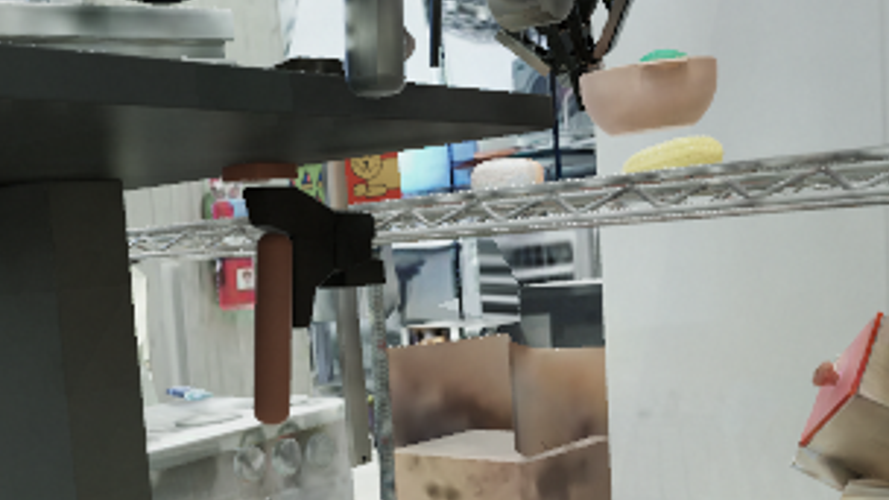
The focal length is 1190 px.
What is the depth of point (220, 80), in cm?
41.4
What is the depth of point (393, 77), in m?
0.461
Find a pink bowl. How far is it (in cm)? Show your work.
Location: (627, 89)
Edge pixels: (585, 106), (715, 87)
Size in pixels = √((715 − 585)² + (106 − 87)²) = 131 px
Physical size ≈ 11.1 cm
Depth = focal length × physical size / size in pixels = 1190 × 11.1 / 131 = 100.8 cm
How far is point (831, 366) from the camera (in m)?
1.060
